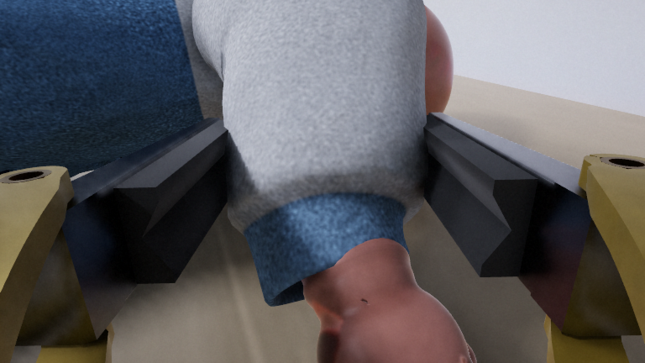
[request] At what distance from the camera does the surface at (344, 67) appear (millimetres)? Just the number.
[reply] 97
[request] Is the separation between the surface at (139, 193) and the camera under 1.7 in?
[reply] Nope
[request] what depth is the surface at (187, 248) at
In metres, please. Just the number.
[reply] 0.08
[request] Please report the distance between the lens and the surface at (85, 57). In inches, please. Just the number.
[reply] 5
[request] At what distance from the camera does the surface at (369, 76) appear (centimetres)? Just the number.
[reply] 10
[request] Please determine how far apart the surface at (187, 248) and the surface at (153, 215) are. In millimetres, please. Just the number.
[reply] 14
